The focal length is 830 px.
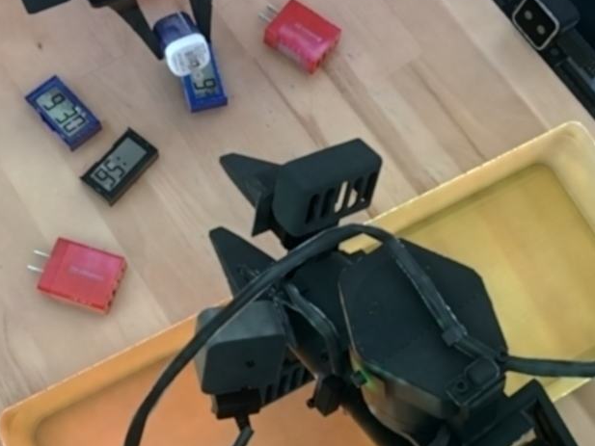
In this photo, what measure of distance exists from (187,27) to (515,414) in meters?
0.35

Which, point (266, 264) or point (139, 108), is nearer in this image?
point (266, 264)

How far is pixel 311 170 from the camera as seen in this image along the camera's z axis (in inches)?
15.63

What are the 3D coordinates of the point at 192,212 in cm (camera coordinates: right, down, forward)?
(-8.8, -0.9, 69.4)

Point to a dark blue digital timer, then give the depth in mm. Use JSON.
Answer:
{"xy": [76, 116], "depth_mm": 697}

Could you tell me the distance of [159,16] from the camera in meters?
0.75

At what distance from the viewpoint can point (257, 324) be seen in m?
0.41

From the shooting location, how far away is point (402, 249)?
323 millimetres

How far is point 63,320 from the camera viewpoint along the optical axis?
2.159ft

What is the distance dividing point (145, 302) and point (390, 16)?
13.65 inches

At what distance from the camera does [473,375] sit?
0.31 meters

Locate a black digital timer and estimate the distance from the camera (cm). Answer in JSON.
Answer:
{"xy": [120, 169], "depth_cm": 68.6}

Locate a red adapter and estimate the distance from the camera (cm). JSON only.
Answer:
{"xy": [92, 276], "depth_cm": 64.3}

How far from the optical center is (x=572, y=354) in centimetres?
68.4

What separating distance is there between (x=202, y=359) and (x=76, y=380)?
0.699ft

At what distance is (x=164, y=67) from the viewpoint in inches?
28.85

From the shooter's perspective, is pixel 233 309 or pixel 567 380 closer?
pixel 233 309

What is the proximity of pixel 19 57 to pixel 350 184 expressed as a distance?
433 mm

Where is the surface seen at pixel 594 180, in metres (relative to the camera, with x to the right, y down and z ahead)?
(0.248, -0.036, 0.690)

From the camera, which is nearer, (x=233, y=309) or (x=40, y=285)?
(x=233, y=309)
